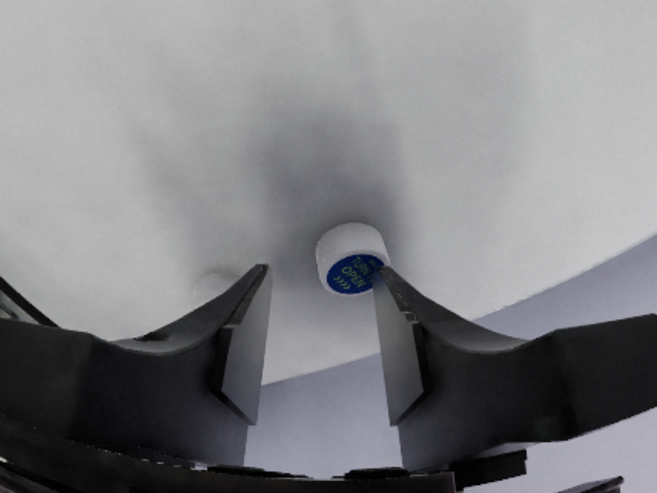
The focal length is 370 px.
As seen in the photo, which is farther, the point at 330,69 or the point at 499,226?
the point at 499,226

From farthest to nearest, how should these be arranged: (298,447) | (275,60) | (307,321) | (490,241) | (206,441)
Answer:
(298,447) > (307,321) > (490,241) > (275,60) > (206,441)

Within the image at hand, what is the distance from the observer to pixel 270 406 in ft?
1.008

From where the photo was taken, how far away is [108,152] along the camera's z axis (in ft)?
0.372

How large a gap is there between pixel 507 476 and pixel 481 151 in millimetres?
117

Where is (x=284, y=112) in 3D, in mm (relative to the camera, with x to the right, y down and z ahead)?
(-14, -44, 115)

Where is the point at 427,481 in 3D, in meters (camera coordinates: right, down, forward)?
(0.008, 0.020, 0.026)

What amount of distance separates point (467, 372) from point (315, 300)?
5.12 inches

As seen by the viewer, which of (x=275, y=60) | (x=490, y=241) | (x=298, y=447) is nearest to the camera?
(x=275, y=60)

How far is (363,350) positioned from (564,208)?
0.148m

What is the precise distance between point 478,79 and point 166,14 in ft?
0.346

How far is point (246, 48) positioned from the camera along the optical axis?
0.098 meters

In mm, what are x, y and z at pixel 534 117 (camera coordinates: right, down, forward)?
(84, -51, 127)

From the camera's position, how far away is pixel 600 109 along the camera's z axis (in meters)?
0.126

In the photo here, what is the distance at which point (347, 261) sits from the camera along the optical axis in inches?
5.74

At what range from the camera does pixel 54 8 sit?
74mm

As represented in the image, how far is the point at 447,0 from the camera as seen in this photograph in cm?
9.4

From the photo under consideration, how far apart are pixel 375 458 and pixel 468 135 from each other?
237 mm

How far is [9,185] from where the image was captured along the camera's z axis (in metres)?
0.112

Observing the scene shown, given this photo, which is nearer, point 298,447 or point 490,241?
point 490,241

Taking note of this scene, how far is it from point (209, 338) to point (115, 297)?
121 mm

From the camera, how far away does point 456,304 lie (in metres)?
0.210

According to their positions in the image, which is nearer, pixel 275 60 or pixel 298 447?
pixel 275 60
